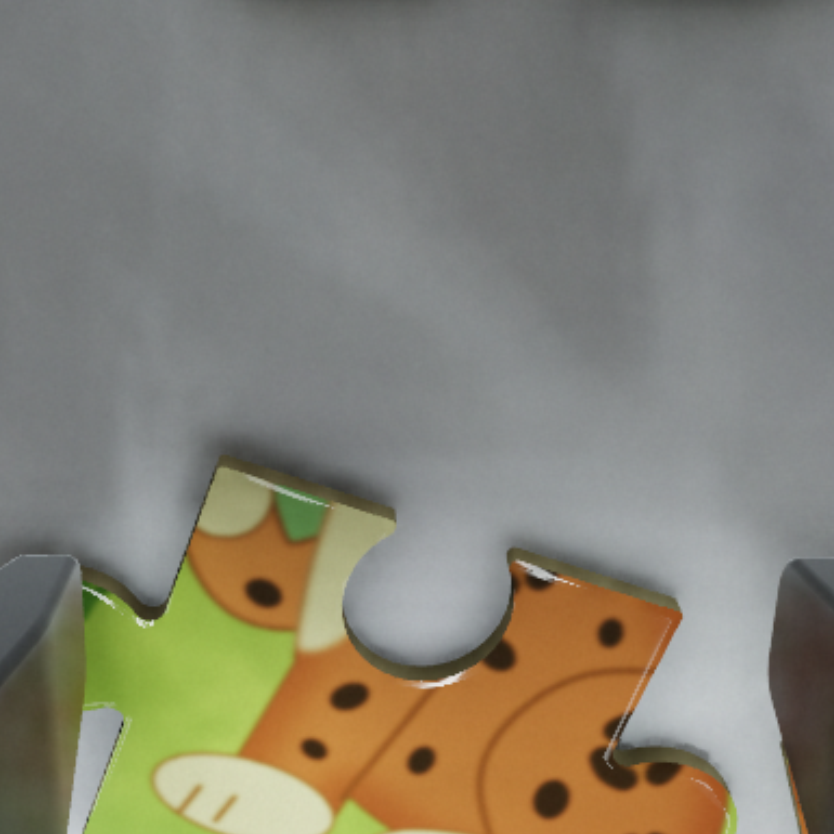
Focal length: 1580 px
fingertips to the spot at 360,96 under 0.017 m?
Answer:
No.
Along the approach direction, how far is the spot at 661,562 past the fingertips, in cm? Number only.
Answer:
1.9
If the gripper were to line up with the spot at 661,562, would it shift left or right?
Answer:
right
